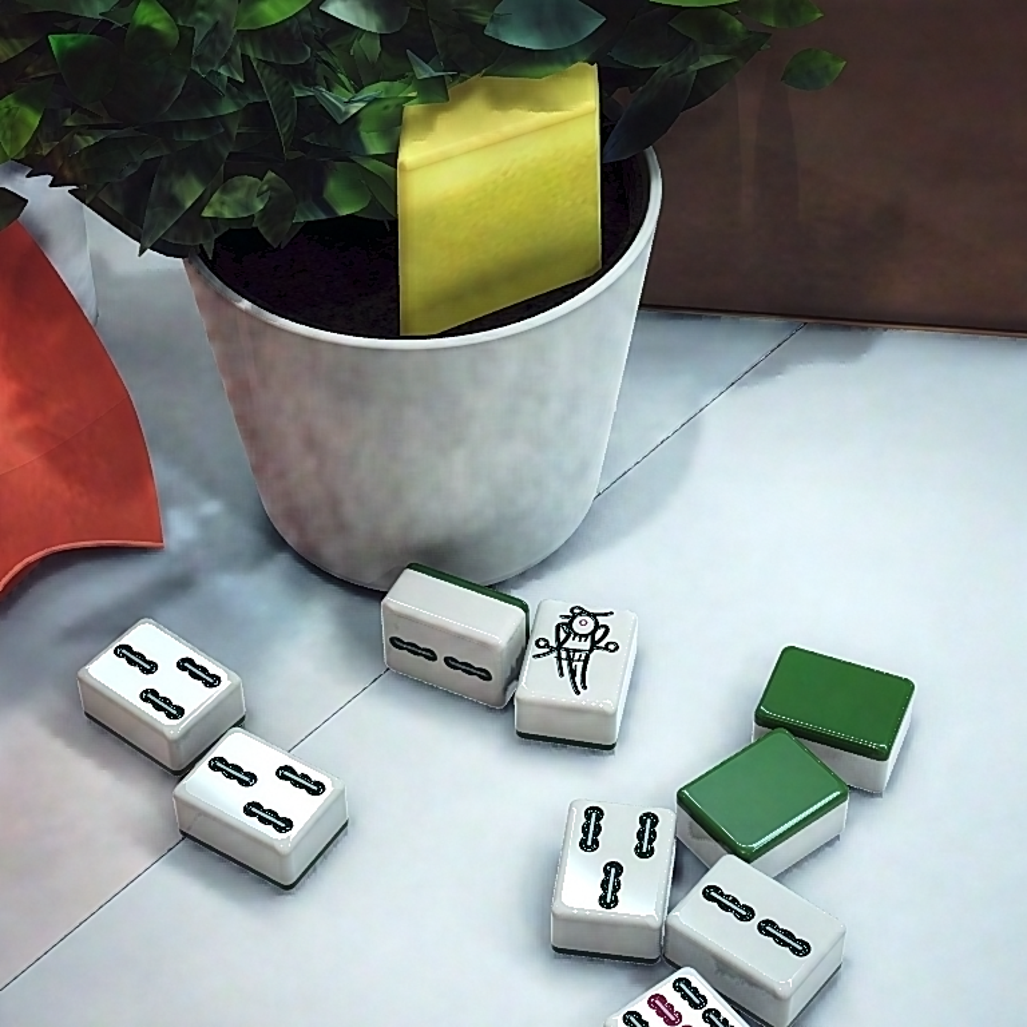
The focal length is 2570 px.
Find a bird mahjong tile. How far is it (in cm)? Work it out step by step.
Position in the image: (564, 654)
Edges: (565, 744), (586, 604)
Apparent size = √((586 - 565)² + (744 - 604)²) = 142 px
Physical size ≈ 4.7 cm
Distance from the camera = focal length × physical size / apparent size = 2570 × 4.7 / 142 = 85.1 cm
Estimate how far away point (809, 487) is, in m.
0.910
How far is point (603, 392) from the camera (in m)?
0.832
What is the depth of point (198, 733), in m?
0.815
